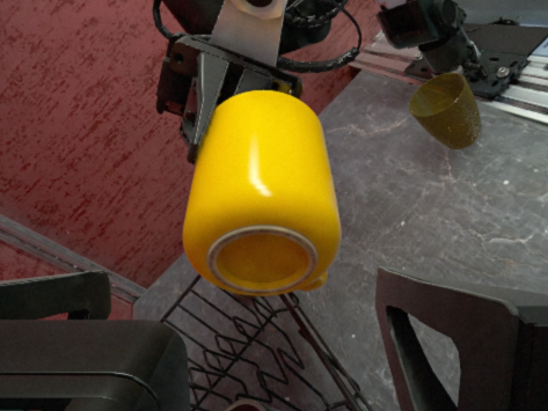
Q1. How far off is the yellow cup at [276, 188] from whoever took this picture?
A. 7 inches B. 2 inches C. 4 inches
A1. A.

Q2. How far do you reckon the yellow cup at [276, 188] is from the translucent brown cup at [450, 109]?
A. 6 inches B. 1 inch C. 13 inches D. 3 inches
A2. C.

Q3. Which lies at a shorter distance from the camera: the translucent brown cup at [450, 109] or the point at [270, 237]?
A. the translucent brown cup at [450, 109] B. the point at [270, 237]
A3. B.

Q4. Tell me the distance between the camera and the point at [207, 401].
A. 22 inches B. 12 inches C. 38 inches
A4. A.

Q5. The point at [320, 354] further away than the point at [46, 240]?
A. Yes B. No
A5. B.

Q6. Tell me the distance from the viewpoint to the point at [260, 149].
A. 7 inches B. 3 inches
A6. A.

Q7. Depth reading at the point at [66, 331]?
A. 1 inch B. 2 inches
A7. B.

